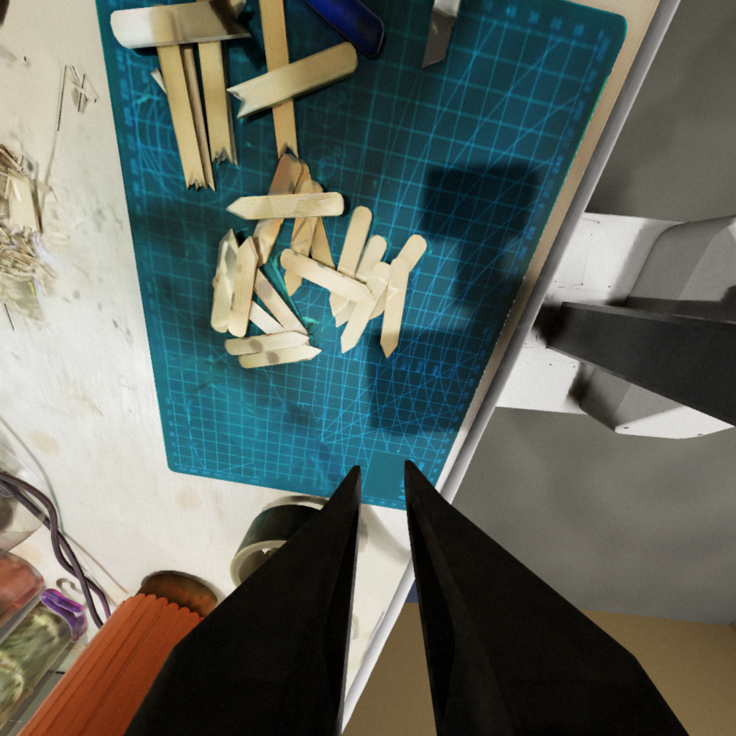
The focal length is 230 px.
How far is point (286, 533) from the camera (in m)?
0.177
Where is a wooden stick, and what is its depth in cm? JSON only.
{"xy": [374, 284], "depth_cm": 13.4}
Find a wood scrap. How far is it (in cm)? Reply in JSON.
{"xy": [21, 187], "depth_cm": 12.7}
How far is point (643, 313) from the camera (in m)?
0.414
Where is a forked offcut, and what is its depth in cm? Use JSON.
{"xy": [272, 93], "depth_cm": 10.6}
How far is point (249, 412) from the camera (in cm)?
17.6
